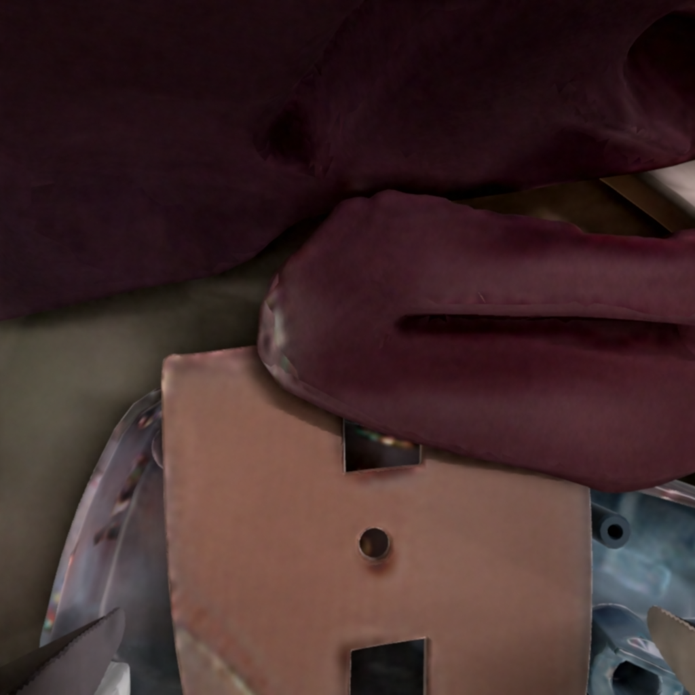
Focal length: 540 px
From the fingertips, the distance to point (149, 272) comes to 3.0 inches.
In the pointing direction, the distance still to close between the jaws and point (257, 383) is 0.2 inches.
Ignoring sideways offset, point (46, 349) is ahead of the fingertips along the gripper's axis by 1.4 inches.
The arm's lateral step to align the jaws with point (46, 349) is 3.0 inches left.
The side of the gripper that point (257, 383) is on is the left.
